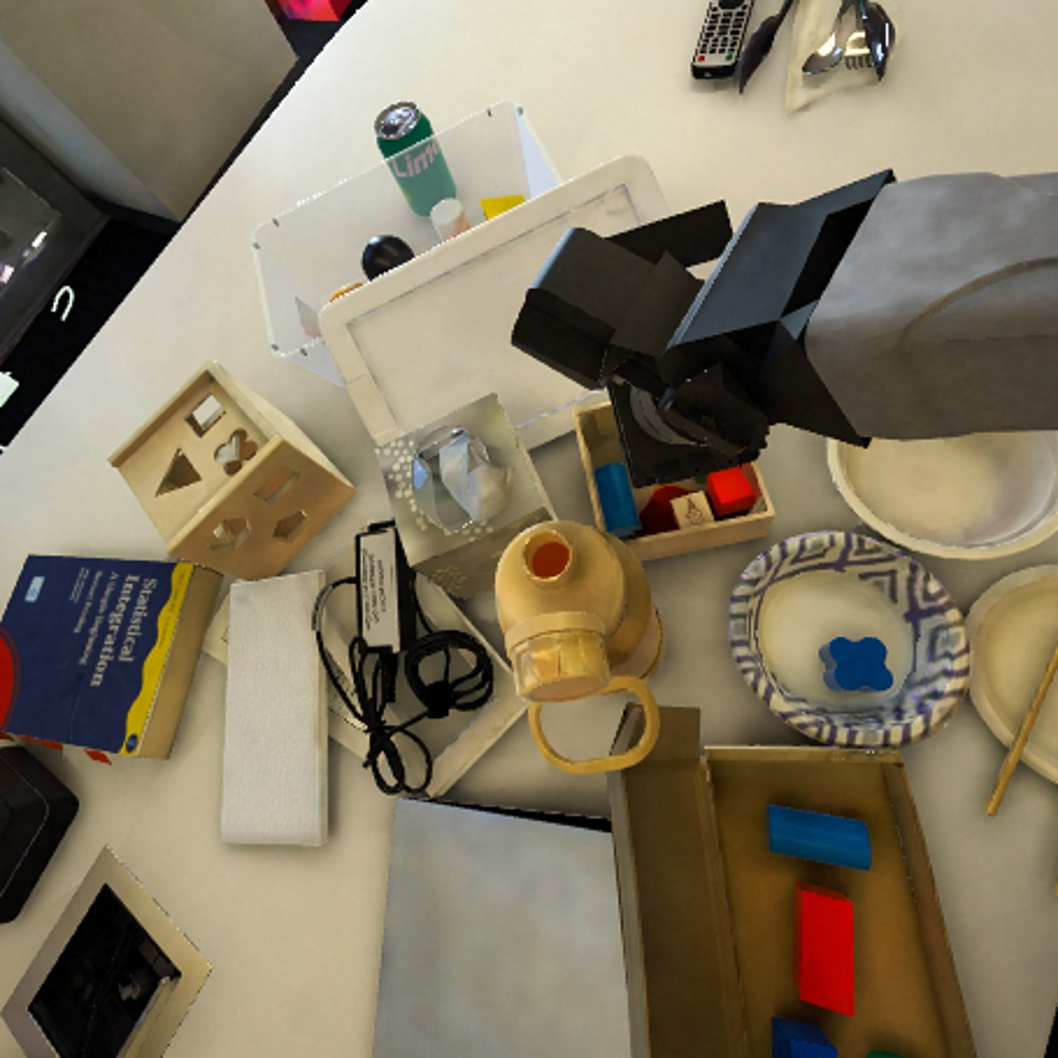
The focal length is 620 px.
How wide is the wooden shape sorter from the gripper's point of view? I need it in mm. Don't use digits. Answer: one hundred ninety-six millimetres
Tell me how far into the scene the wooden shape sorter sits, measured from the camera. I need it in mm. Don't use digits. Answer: five hundred fifty-five millimetres
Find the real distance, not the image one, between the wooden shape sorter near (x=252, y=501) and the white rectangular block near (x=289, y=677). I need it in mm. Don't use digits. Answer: one hundred sixty-five millimetres
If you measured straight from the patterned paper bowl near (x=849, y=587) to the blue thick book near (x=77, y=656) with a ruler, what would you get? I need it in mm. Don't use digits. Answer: seven hundred eighteen millimetres
